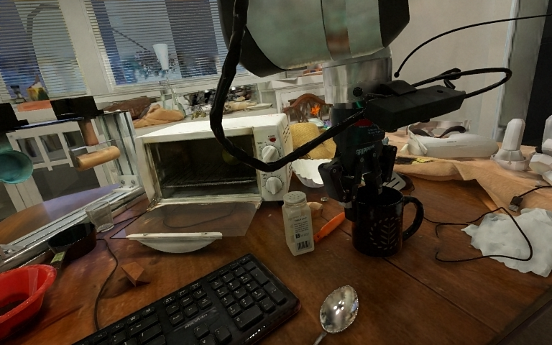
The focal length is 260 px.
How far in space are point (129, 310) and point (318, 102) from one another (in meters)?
2.00

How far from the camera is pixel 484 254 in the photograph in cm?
40.0

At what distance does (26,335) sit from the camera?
1.201 feet

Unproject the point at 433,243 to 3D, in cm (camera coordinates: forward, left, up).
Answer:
(44.5, -27.0, -12.1)

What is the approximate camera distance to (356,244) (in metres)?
0.45

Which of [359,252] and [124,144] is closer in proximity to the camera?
[359,252]

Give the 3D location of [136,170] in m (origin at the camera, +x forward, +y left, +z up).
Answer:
(0.774, 0.414, 0.005)

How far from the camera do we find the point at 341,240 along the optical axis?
1.589ft

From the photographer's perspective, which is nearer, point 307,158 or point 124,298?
point 124,298

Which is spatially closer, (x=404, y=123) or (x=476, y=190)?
(x=404, y=123)

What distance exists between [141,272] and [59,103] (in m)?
0.47

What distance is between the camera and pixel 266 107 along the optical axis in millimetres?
2194

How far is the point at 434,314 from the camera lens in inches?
12.61

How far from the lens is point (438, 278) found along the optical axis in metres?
0.37

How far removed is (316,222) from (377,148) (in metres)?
0.23

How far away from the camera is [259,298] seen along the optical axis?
0.35 meters

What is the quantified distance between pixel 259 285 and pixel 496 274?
1.098 ft

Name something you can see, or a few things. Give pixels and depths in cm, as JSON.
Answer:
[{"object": "white vr headset", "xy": [463, 147], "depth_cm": 76.9}, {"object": "slotted spatula", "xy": [321, 233], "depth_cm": 49.6}, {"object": "black measuring cup", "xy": [77, 234], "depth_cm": 58.7}]
